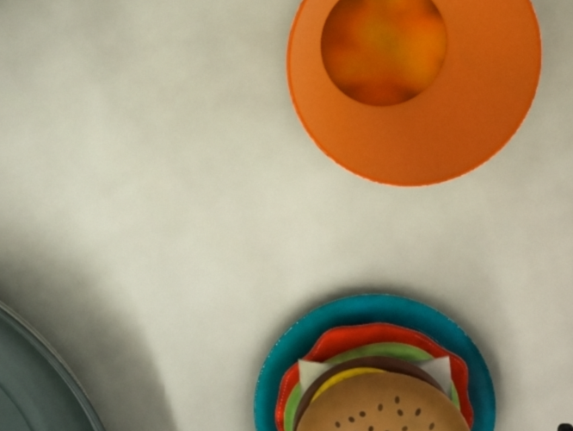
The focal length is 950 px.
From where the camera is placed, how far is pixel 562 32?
37.1 centimetres

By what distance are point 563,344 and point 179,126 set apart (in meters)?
0.183

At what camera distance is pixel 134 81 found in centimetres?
37.1

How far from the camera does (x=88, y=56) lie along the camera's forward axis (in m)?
0.368

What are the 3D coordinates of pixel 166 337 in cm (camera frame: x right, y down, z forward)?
(-5.0, 5.1, 39.7)

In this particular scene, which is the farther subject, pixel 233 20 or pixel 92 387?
pixel 92 387

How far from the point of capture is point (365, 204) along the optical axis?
0.386 metres

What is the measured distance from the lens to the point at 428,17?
14.41 inches

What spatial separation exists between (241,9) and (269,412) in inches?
6.50

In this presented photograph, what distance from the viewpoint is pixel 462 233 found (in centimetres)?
38.9

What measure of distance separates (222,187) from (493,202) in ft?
0.359

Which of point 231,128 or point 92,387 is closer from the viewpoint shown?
point 231,128

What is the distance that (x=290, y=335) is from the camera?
0.389 meters

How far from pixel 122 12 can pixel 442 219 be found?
15.2 centimetres

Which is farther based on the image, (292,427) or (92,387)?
(92,387)

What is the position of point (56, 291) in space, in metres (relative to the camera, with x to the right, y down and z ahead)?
(-0.096, 0.032, 0.392)

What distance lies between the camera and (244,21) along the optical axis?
0.367 meters
